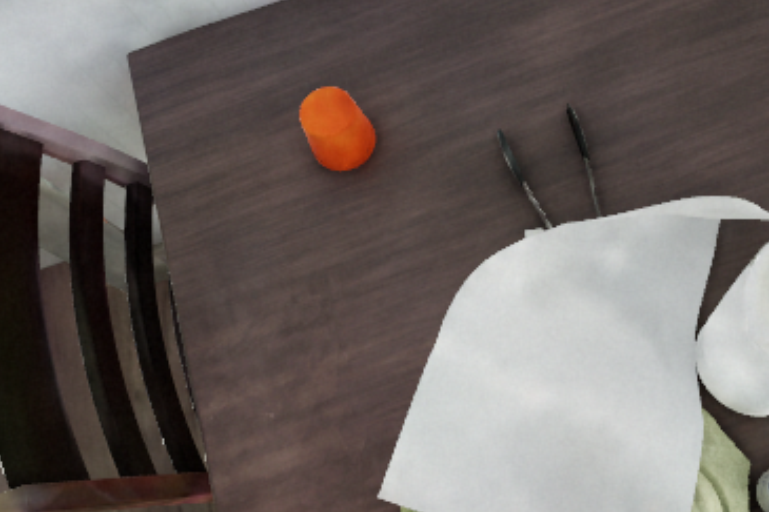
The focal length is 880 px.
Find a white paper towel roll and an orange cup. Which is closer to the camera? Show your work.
White paper towel roll: at (559, 414), depth: about 81.5 cm
Orange cup: at (348, 148), depth: about 99.3 cm
Comparison: 81.5 < 99.3
Answer: white paper towel roll
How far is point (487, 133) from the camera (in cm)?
103.6
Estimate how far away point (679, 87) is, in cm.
103.8
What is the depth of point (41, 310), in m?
0.885
